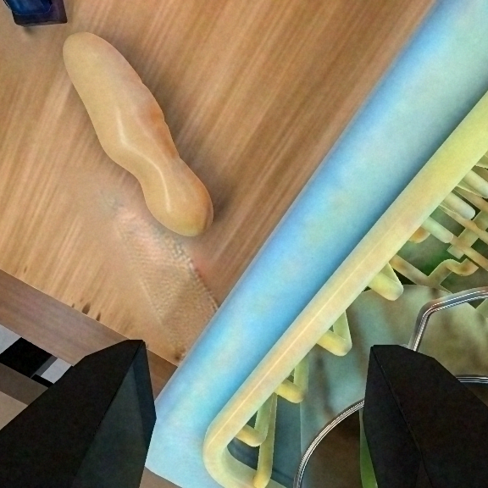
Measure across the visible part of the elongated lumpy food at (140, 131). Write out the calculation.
Physical size ≈ 3.0 cm
Edges: (105, 151), (164, 118)
Size in pixels = sqrt((164 - 105)^2 + (151 - 118)^2) = 68 px
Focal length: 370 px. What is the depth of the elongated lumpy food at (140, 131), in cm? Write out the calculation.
Distance from the camera = focal length * physical size / size in pixels = 370 * 3.0 / 68 = 16.3 cm
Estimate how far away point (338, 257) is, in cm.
11.4
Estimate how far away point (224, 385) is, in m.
0.133
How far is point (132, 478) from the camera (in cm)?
6.5
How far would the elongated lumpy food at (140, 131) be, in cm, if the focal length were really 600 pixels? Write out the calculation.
Distance from the camera = focal length * physical size / size in pixels = 600 * 3.0 / 68 = 26.5 cm
